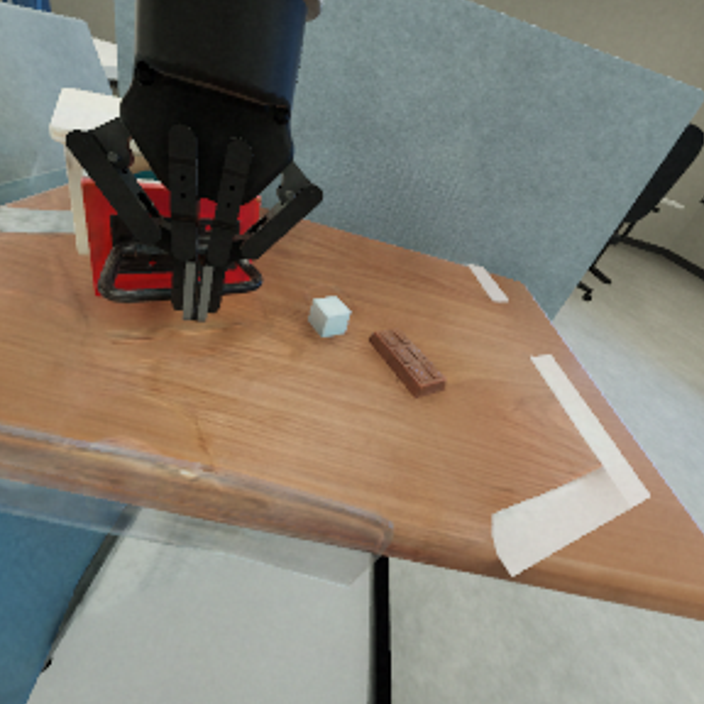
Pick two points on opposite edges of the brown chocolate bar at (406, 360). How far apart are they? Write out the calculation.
Real span ≈ 6.6 cm
Edge pixels: (381, 330), (433, 393)
Span in the image = sqrt((433 - 381)^2 + (393 - 330)^2) = 82 px
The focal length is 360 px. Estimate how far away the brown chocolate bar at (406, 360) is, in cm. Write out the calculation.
Depth = focal length * real span / span in the image = 360 * 6.6 / 82 = 29.0 cm
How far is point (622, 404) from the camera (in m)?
1.577
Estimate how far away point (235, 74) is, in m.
0.156
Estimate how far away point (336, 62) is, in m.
0.423
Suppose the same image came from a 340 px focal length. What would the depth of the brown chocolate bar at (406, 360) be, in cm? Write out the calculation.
Depth = focal length * real span / span in the image = 340 * 6.6 / 82 = 27.4 cm
